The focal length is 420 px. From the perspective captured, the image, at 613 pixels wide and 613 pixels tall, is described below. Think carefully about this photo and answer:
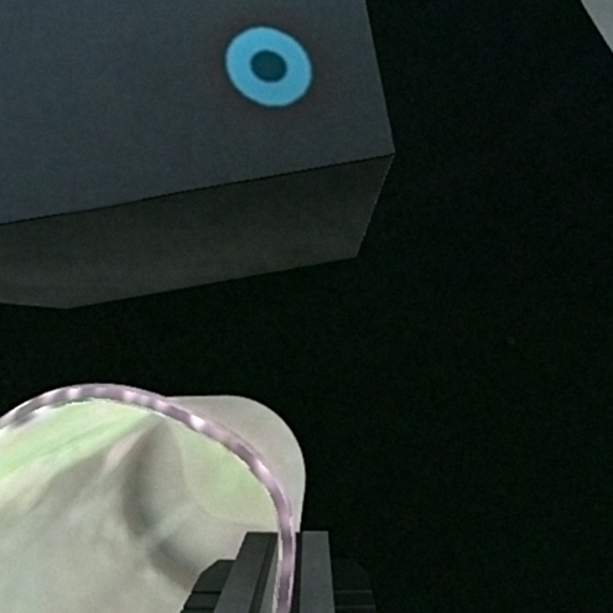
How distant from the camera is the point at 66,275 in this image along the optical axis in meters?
0.103

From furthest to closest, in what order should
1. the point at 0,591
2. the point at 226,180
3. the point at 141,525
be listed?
the point at 141,525
the point at 0,591
the point at 226,180

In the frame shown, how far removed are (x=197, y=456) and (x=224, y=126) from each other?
109 mm

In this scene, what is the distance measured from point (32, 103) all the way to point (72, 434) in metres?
0.064

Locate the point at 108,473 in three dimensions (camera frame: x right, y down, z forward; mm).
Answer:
(-56, 47, 125)

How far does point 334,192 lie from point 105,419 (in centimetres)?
7.1

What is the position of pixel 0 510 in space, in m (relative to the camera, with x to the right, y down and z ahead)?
(-0.061, 0.041, 0.089)

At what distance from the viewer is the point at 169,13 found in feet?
0.213

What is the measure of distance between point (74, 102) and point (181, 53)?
1.8 centimetres

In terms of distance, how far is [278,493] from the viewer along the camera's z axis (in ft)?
0.207

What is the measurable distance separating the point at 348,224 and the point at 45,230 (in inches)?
2.43

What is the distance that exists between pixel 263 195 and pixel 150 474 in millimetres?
109

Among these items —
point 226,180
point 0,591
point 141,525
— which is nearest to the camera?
point 226,180

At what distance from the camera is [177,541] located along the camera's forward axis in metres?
0.138

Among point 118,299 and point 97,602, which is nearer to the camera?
point 97,602

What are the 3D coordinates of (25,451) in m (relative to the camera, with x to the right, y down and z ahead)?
(-0.052, 0.026, 0.081)

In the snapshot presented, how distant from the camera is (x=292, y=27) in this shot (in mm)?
64

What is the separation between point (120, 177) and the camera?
0.210 ft

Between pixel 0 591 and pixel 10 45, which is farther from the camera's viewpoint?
pixel 0 591

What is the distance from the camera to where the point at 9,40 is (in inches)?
2.61

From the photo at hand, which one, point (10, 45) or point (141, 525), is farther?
point (141, 525)

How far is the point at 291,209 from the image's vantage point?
0.081 m

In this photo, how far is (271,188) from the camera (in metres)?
0.068
